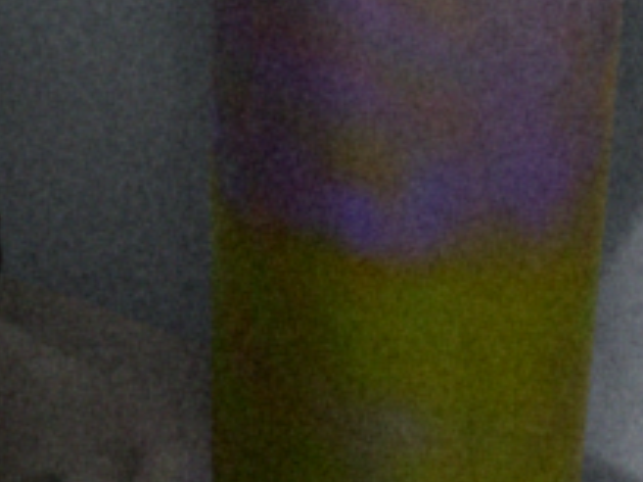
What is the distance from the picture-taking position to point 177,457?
4.39 inches

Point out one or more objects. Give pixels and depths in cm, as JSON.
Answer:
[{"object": "pink roll", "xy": [418, 283], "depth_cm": 9.0}]

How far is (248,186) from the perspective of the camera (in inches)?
3.70

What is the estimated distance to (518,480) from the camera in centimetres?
9.8

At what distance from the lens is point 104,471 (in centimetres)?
10.8

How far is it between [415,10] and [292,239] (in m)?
0.019

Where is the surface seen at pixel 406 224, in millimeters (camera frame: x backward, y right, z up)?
(-88, 6, 1)

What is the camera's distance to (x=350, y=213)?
0.089m

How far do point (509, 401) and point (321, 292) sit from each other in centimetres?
1.6

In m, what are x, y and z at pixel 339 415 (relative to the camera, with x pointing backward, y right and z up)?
(-0.095, 0.001, -0.013)

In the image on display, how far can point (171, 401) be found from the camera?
0.117m

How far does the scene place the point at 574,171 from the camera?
0.091 m

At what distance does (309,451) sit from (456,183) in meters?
0.024

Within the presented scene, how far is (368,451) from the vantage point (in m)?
0.095

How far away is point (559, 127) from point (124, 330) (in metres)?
0.049
